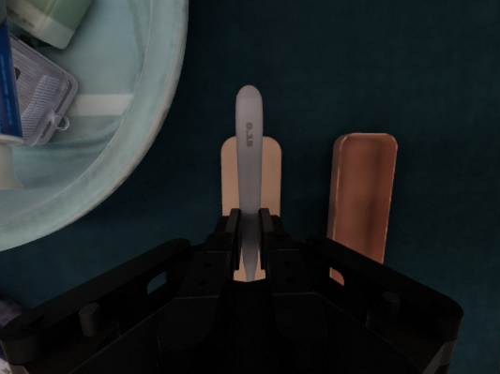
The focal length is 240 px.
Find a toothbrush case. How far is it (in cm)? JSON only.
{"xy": [356, 221], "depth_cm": 21.8}
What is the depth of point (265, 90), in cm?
19.1
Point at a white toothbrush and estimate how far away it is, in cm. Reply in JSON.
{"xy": [250, 199], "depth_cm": 14.6}
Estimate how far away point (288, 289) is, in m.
0.070
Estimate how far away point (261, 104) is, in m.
0.133
